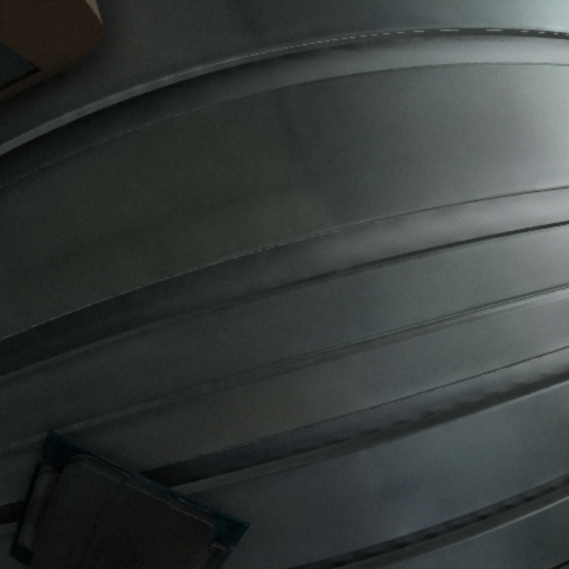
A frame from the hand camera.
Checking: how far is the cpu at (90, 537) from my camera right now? 0.088 m
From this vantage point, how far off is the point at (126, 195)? 0.085 m
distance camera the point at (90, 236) 0.085 m
